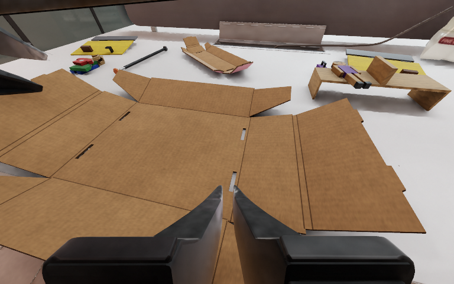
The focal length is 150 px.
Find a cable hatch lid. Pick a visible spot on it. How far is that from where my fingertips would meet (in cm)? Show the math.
Where the fingertips would meet: at (227, 190), depth ≈ 10.8 cm
Cable hatch lid: at (259, 36), depth ≈ 56.9 cm
Ahead = object depth - fingertip depth = 56.9 - 10.8 = 46.1 cm
Right of the fingertips ≈ 12.1 cm
Down from the fingertips ≈ -42.5 cm
Distance = √(ahead² + right² + down²) = √(46.1² + 12.1² + (-42.5)²) = 63.9 cm
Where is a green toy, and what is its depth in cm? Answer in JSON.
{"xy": [75, 67], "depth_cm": 36.6}
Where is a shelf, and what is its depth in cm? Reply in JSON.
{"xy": [433, 92], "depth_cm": 26.0}
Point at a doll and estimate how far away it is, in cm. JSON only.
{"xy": [346, 73], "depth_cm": 26.1}
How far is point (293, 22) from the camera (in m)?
0.553
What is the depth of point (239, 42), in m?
0.583
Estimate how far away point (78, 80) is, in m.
0.265
